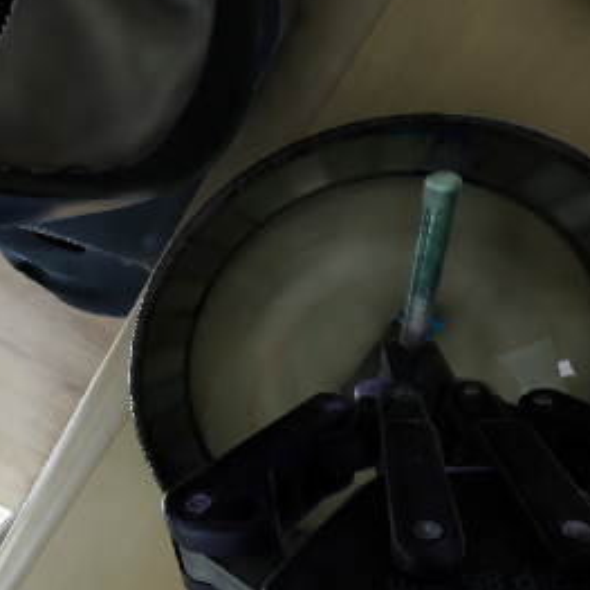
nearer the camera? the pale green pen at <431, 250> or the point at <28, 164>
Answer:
the pale green pen at <431, 250>
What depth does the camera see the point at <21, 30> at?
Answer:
approx. 174 mm
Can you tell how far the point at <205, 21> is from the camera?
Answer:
approx. 161 mm
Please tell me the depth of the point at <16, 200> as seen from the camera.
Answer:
approx. 168 mm
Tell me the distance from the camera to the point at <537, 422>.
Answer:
approx. 108 mm
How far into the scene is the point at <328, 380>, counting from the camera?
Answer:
approx. 213 mm
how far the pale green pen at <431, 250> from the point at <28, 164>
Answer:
approx. 131 mm
